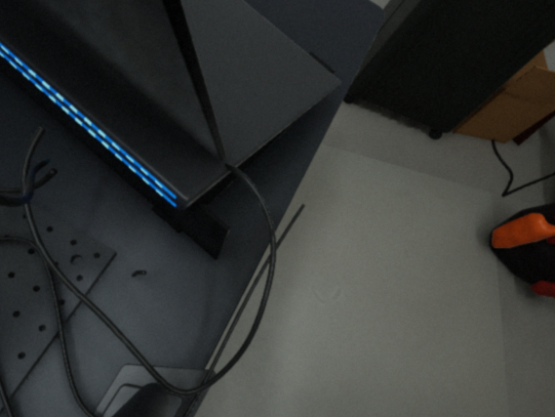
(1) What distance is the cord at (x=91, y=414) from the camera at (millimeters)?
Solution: approximately 302mm
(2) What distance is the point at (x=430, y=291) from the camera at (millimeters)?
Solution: approximately 1312mm
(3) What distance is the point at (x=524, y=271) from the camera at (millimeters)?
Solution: approximately 1347mm
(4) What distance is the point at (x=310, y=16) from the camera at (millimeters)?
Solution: approximately 570mm
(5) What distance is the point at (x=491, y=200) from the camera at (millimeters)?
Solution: approximately 1540mm
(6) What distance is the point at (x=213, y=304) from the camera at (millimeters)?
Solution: approximately 377mm
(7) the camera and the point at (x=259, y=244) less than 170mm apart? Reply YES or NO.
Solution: NO
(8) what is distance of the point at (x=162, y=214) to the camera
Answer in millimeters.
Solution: approximately 392mm
